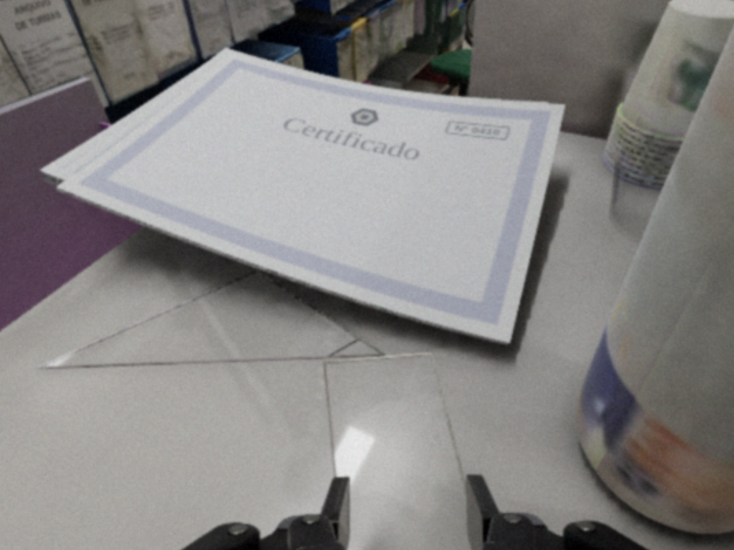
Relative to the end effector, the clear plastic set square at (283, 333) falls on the left.
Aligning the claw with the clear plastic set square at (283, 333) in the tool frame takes 6.9 cm to the left and 5.4 cm up.
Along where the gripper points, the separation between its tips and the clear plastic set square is 9.4 cm.
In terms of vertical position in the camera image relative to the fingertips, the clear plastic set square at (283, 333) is further up.
